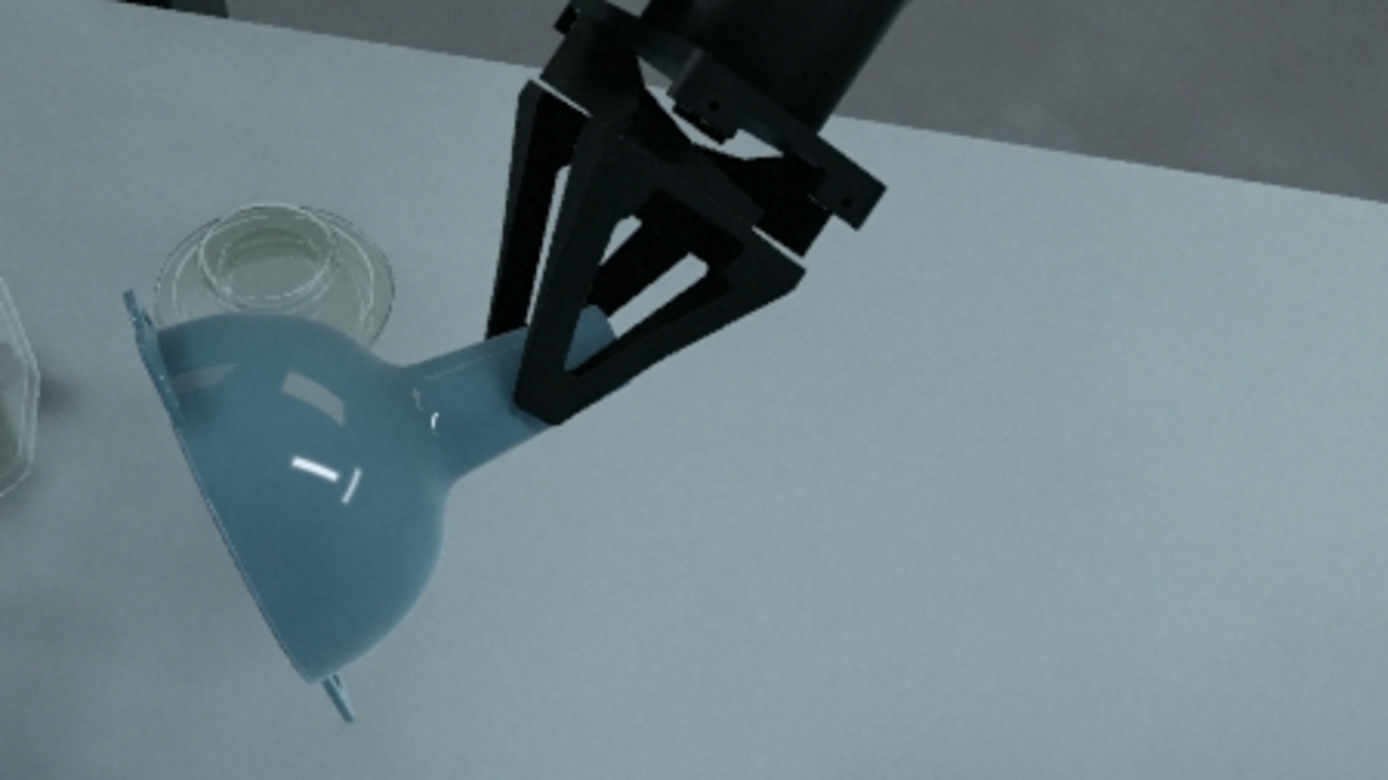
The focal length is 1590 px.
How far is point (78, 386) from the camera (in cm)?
65.3
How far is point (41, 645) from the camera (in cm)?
58.8
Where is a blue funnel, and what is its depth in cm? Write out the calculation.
Location: (328, 528)
Edge pixels: (213, 518), (514, 387)
Apparent size = √((514 - 213)² + (518 - 387)²) = 328 px
Actual size ≈ 8.5 cm
Depth = focal length × actual size / apparent size = 1590 × 8.5 / 328 = 41.2 cm
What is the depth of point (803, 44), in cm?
40.1
